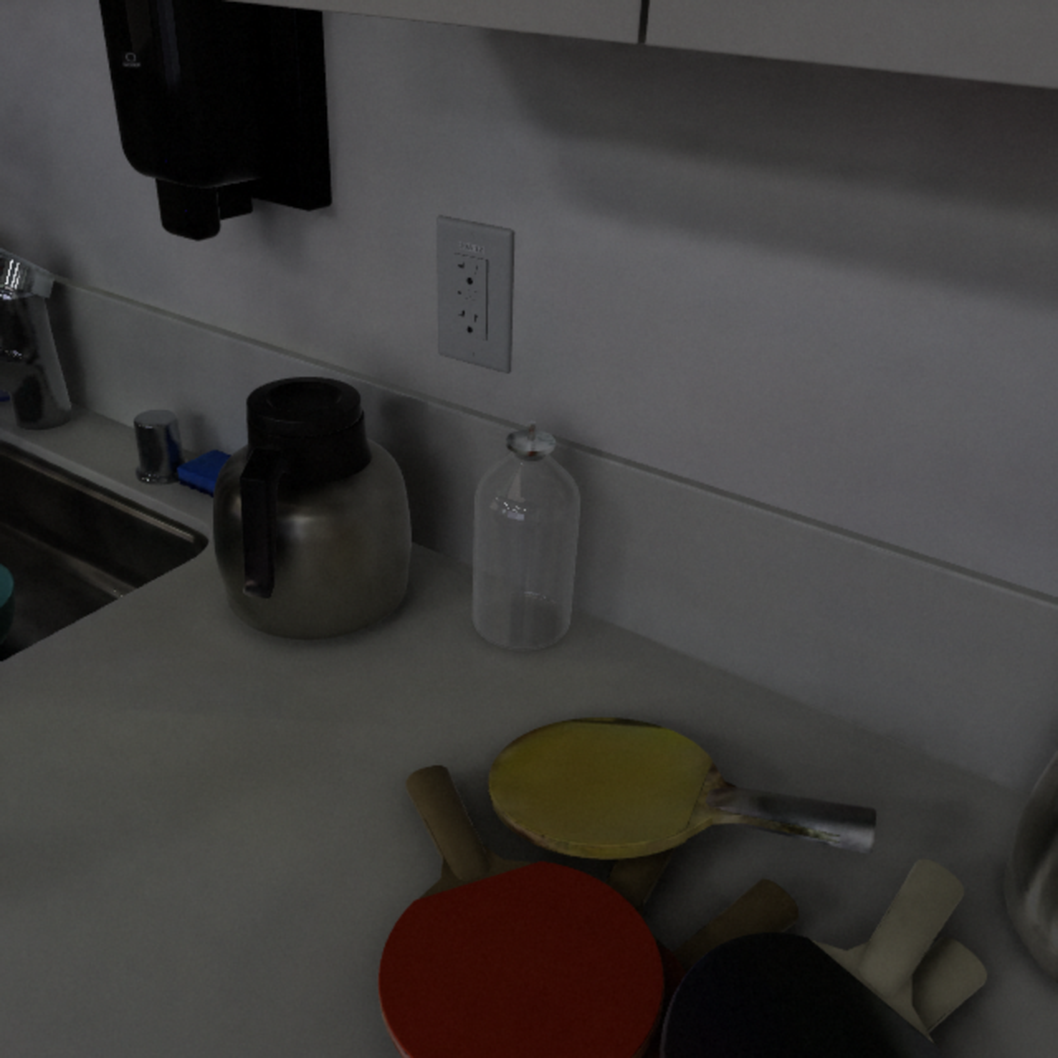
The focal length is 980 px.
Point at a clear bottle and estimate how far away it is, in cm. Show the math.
Pixel: (539, 509)
Edge pixels: (522, 651), (530, 421)
Apparent span = √((530 − 522)² + (651 − 421)²) = 230 px
Real span ≈ 18.9 cm
Depth = focal length × real span / apparent span = 980 × 18.9 / 230 = 80.5 cm
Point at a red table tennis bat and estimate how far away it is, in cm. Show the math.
Pixel: (529, 997)
Edge pixels: (403, 911), (637, 911)
Apparent span = 637 − 403 = 234 px
Real span ≈ 13.1 cm
Depth = focal length × real span / apparent span = 980 × 13.1 / 234 = 54.9 cm
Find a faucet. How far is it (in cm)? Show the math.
Pixel: (22, 369)
Edge pixels: (11, 299), (43, 429)
Apparent span = √((43 − 11)² + (429 − 299)²) = 134 px
Real span ≈ 14.9 cm
Depth = focal length × real span / apparent span = 980 × 14.9 / 134 = 109.0 cm
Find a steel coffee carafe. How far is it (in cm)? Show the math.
Pixel: (329, 508)
Edge pixels: (305, 436), (319, 639)
Apparent span = √((319 − 305)² + (639 − 436)²) = 203 px
Real span ≈ 16.9 cm
Depth = focal length × real span / apparent span = 980 × 16.9 / 203 = 81.6 cm
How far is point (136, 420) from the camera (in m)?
1.00
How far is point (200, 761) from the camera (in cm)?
68.8
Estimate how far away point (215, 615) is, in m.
0.83
